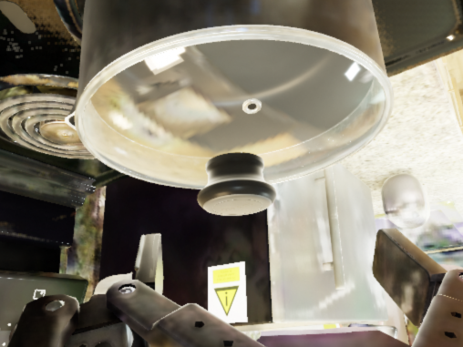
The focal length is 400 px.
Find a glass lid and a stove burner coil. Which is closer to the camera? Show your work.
Glass lid: at (321, 104), depth ≈ 21.9 cm
Stove burner coil: at (58, 137), depth ≈ 45.6 cm
Compare the depths: 21.9 < 45.6
Answer: glass lid
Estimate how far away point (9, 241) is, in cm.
57.9
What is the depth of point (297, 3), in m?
0.187
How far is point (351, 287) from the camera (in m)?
0.634
